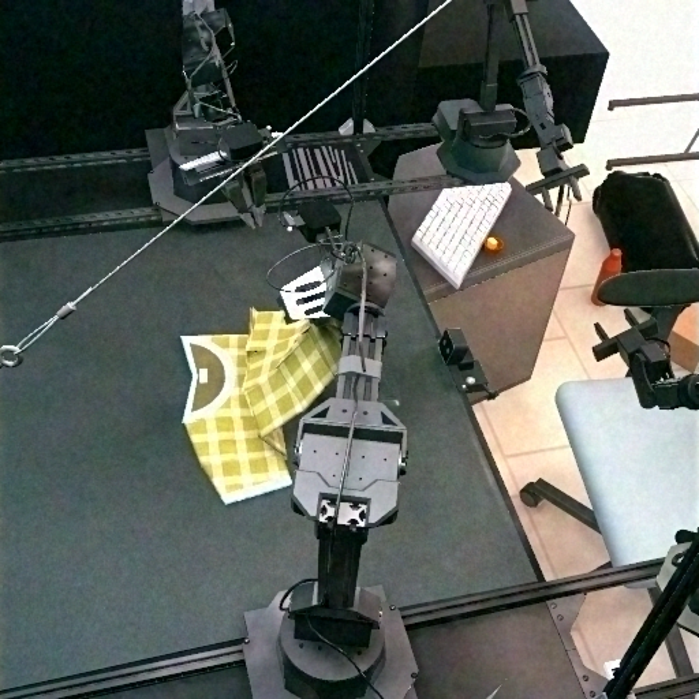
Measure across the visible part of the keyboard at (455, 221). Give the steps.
Physical size ~ 14.0 cm
Endpoints: (431, 207), (485, 238)
Size in the image = sqrt((485 - 431)**2 + (238 - 207)**2) = 62 px
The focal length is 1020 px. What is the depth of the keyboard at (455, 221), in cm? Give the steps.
Depth = focal length * physical size / size in the image = 1020 * 14.0 / 62 = 230.3 cm
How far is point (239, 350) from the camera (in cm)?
161.9
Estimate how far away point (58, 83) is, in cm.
179.9
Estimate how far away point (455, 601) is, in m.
1.34
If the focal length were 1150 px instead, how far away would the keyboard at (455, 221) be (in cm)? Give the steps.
Depth = focal length * physical size / size in the image = 1150 * 14.0 / 62 = 259.7 cm
